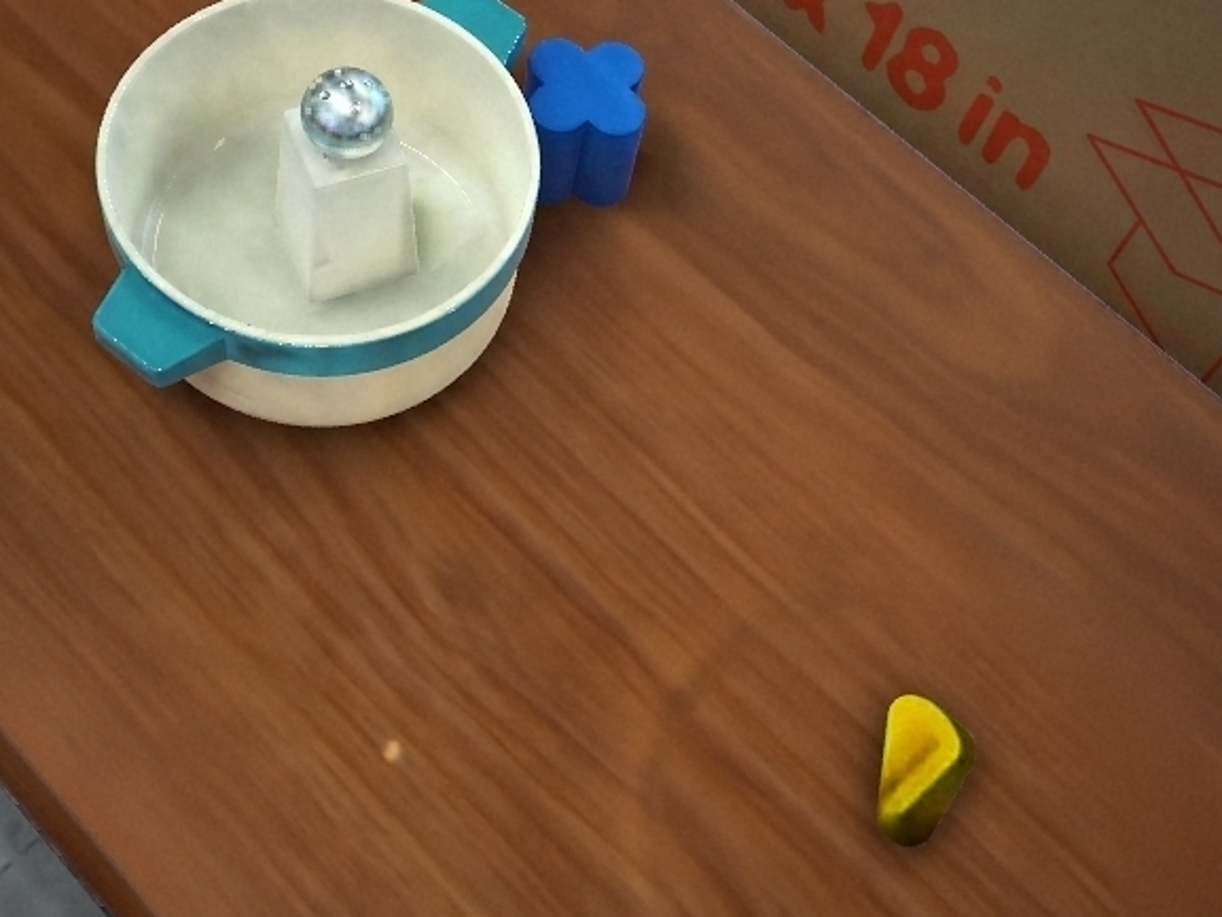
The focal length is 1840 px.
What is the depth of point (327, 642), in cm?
50.9
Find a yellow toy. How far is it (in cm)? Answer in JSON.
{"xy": [915, 767], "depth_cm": 49.5}
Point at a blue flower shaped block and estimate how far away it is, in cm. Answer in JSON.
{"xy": [598, 155], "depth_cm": 56.8}
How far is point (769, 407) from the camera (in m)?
0.559
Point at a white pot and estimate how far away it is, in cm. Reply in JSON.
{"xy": [191, 225], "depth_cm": 57.0}
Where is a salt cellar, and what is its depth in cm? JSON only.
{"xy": [327, 206], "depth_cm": 52.2}
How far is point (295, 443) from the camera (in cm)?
53.9
